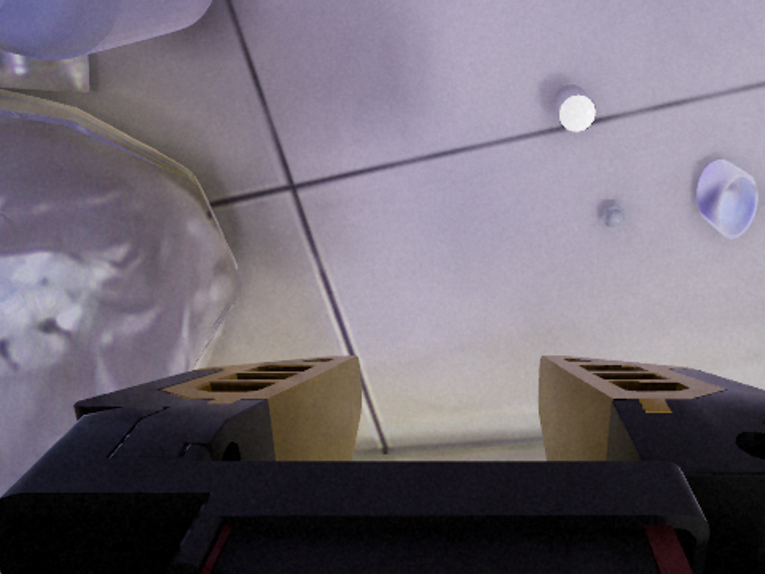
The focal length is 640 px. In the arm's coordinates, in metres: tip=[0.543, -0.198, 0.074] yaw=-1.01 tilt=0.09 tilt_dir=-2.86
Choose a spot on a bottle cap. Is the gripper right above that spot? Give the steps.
Bottle cap: pixel (730, 193)
Going straight down, the gripper lands at: (466, 175)
Gap right in the picture ≈ 0.125 m
Gap up in the picture ≈ -0.008 m
Picture right, in the arm's axes = (cos(yaw), sin(yaw)) = (cos(-1.01), sin(-1.01)) = (0.532, -0.847)
Picture up, in the arm's axes = (-sin(yaw), cos(yaw)) = (0.847, 0.532)
Move = gap right × picture right + gap up × picture up = 0.125 × (0.532, -0.847) + (-0.008) × (0.847, 0.532) = (0.060, -0.110) m
Target = tip + move = (0.543, -0.198) + (0.060, -0.110) = (0.603, -0.308) m
Distance to move = √(0.060² + (-0.110)²) = 0.125 m
Lined up (within 0.02 m)? 0.125 ≥ 0.02, so no
